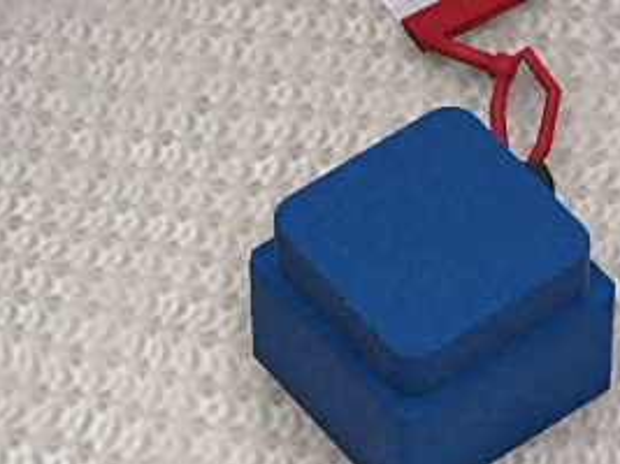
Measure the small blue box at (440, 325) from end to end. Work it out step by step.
Physical size ≈ 7.6 cm
Endpoints: (339, 165), (517, 447)
Apparent size = √((517 - 339)² + (447 - 165)²) = 333 px
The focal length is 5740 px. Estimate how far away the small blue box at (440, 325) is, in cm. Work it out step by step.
Depth = focal length × physical size / apparent size = 5740 × 7.6 / 333 = 131.0 cm
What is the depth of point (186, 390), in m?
1.303
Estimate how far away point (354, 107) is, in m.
1.350
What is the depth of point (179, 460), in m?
1.292
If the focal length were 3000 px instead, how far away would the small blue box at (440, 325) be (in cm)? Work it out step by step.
Depth = focal length × physical size / apparent size = 3000 × 7.6 / 333 = 68.5 cm
